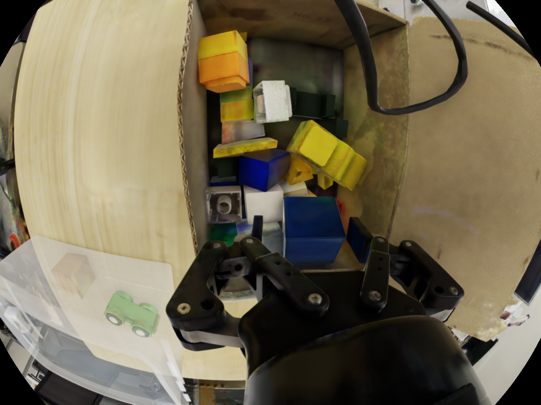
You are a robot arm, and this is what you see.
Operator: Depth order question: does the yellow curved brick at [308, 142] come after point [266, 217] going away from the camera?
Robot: no
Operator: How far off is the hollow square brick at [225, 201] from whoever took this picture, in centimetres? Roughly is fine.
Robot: 18
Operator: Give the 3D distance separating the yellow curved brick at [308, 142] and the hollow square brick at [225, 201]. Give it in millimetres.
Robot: 87
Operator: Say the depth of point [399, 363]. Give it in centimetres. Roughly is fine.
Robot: 3
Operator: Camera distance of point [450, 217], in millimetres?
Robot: 115
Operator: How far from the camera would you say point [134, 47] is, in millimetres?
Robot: 151
